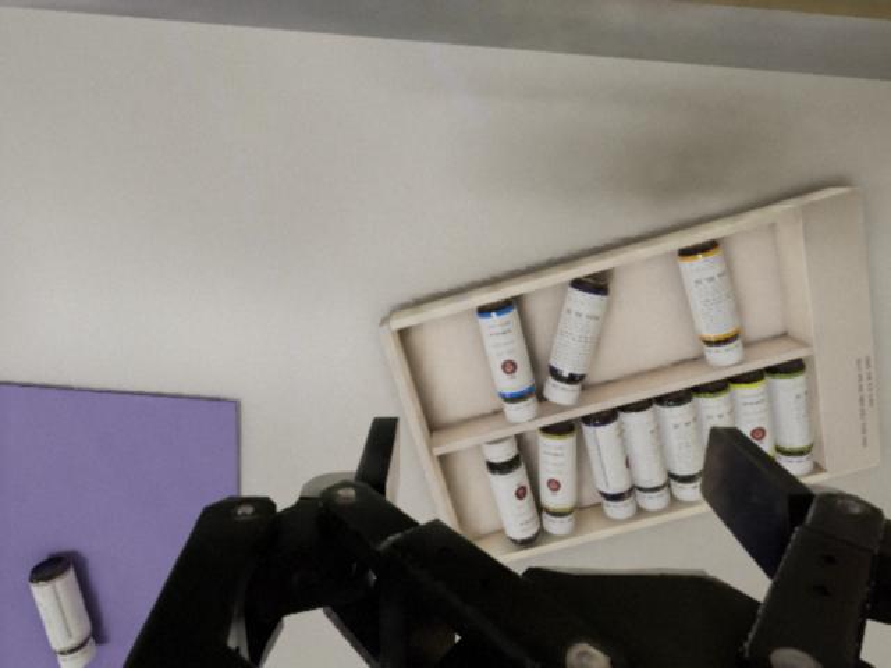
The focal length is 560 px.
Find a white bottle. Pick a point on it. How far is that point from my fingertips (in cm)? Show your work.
Where the fingertips would meet: at (543, 431), depth ≈ 17.1 cm
White bottle: at (575, 309), depth ≈ 33.2 cm
Ahead = object depth − fingertip depth = 33.2 − 17.1 = 16.1 cm
Right of the fingertips ≈ 4.7 cm
Down from the fingertips ≈ -4.4 cm
Distance = √(ahead² + right² + down²) = √(16.1² + 4.7² + (-4.4)²) = 17.3 cm
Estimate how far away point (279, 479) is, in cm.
38.0
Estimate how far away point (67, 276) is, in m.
0.34
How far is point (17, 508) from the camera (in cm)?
37.5
